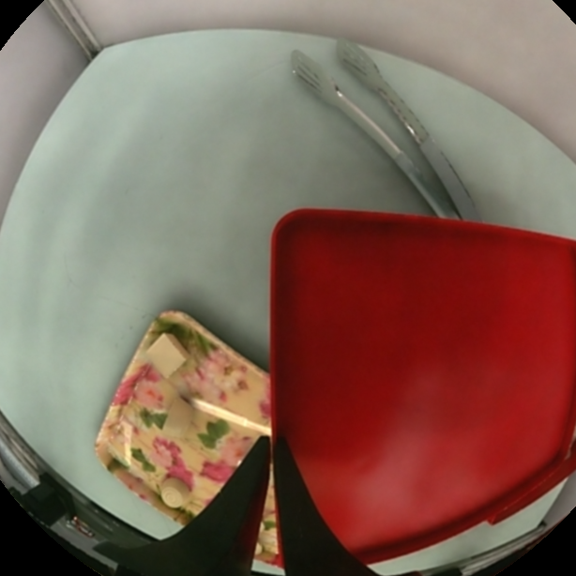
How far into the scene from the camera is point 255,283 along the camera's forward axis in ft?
0.66

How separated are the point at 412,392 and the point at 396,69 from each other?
1.141ft

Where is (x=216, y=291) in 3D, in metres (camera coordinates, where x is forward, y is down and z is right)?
(0.201, 0.003, -0.058)

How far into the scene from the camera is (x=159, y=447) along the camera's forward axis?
0.619 feet

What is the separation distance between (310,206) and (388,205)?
0.07 meters

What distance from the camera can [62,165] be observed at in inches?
8.56

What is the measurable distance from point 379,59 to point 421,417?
37.5 cm

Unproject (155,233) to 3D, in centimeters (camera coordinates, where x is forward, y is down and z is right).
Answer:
(20.6, -4.8, -12.2)

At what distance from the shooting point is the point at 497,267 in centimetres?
11.0

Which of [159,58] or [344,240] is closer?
[344,240]

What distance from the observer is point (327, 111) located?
20.8cm

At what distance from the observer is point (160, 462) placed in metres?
0.19

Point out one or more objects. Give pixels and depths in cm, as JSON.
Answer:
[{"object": "white chocolate", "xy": [176, 494], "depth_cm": 17.2}, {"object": "red box lid", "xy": [416, 416], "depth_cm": 10.2}]

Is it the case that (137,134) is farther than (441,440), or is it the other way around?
(137,134)

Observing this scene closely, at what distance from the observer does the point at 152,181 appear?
8.23 inches

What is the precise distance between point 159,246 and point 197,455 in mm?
193

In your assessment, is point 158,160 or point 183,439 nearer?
point 183,439

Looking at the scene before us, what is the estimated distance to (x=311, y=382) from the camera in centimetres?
10.3
